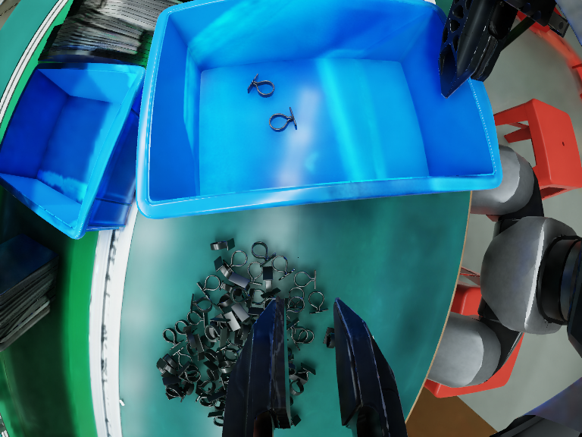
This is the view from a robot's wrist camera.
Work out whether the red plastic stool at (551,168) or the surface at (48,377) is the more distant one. The red plastic stool at (551,168).
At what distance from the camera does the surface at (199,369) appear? Around 19.4cm.
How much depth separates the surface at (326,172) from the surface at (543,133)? Around 34.3cm.
